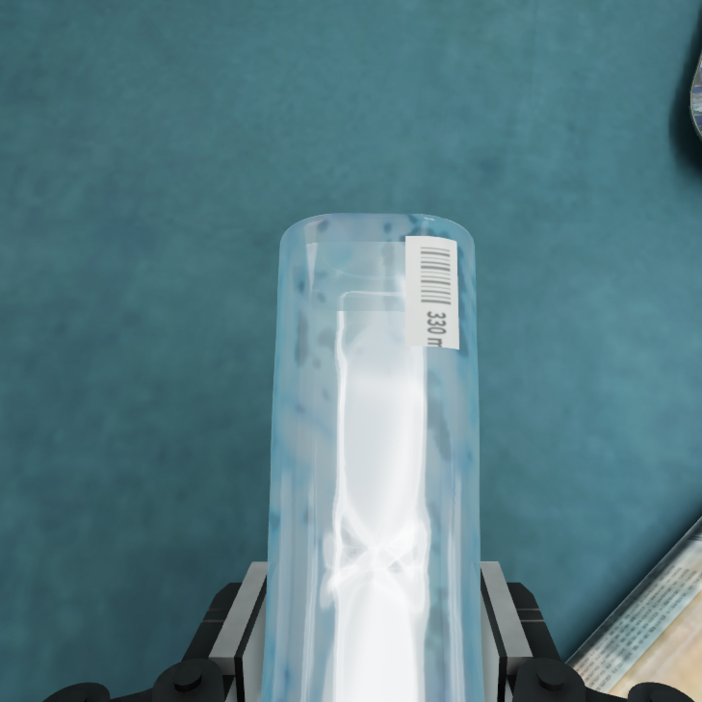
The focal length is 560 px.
### From the camera, how far is the clear bottle located at (355, 670) in centimetres?
Approx. 10.8 cm

### What is the depth value of the spot at (657, 222) in centimetres?
Approx. 25.2 cm

### In terms of distance from the camera, does the spot at (425, 11) exceed the spot at (427, 344)?
Yes

### how far between the spot at (502, 611) and the spot at (555, 69)
[centimetres]
Approx. 26.3 cm

### Give the 3D distance separating the spot at (425, 11) and the spot at (427, 344). [centimetres]
Approx. 24.1 cm

### What's the z-distance of the spot at (504, 489) from the camera in centimetres?
Approx. 22.6 cm

